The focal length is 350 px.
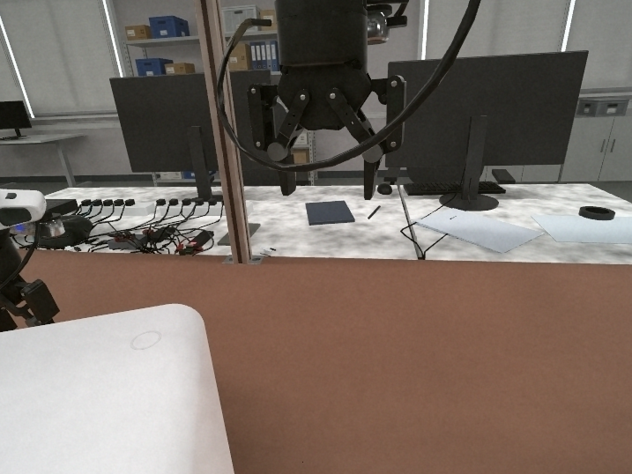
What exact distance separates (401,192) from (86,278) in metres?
1.129

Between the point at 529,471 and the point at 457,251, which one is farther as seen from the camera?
the point at 457,251

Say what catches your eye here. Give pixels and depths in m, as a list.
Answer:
- paper [470, 229]: 1.010 m

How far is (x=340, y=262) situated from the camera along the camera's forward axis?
0.863 m

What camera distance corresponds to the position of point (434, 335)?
0.599m

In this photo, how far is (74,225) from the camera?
1.108 m

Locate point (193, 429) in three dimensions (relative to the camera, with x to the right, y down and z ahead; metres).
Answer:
(-0.048, 0.075, 0.137)

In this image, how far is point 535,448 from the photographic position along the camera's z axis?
0.411 m

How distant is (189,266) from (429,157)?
0.874 meters

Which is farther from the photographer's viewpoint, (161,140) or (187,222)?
(161,140)

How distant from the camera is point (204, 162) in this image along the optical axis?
4.304 feet

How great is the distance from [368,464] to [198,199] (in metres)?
1.061

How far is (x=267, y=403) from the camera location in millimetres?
485

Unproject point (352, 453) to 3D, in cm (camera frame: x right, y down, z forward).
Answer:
(4.2, 25.5, 41.4)

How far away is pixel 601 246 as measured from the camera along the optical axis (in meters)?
0.892

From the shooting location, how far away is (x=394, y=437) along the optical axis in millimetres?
430

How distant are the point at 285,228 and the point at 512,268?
0.637 m

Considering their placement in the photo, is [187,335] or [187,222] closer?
[187,335]
